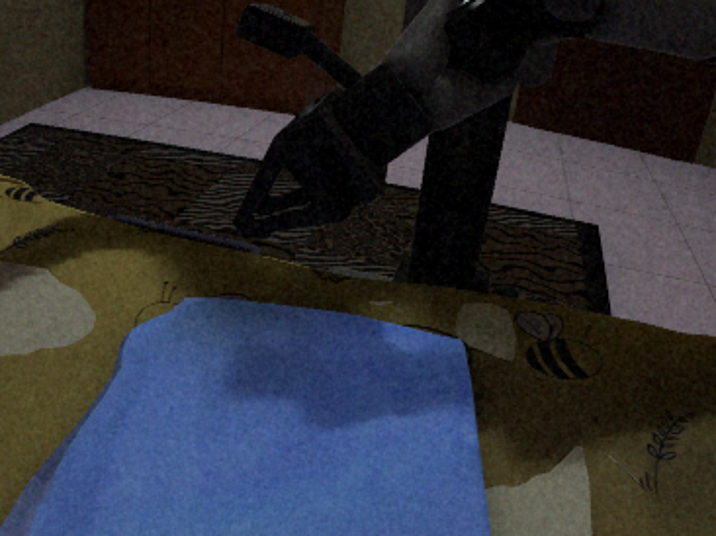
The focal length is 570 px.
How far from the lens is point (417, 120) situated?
0.333 m

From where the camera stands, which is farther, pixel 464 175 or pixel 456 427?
pixel 464 175

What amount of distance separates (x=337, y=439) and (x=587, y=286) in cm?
127.3

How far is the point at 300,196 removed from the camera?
1.346ft

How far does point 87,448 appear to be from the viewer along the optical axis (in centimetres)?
30.0

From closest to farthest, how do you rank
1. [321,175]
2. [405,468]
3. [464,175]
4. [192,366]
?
1. [405,468]
2. [321,175]
3. [192,366]
4. [464,175]

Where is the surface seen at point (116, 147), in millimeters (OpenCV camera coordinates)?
(-931, -442, 1997)

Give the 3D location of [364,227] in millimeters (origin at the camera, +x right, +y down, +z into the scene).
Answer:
(19, -115, 1618)

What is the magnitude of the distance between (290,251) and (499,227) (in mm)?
648

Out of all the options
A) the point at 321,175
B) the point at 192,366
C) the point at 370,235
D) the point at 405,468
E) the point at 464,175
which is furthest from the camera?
the point at 370,235

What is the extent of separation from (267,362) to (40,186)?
168.6cm

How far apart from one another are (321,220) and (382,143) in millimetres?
61

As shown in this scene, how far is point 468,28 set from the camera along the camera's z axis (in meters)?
0.328

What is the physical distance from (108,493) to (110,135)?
2113mm

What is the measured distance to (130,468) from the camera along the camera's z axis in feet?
0.965

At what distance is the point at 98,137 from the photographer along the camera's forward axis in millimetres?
2073

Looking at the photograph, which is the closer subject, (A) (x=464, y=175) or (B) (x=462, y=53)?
(B) (x=462, y=53)

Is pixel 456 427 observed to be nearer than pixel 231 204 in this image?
Yes

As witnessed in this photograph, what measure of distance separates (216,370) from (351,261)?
1.096 m

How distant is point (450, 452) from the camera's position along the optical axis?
327 mm

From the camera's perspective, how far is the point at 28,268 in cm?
47.2

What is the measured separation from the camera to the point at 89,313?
17.38 inches

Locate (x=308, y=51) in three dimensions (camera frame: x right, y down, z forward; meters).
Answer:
(-0.034, -0.135, 0.338)
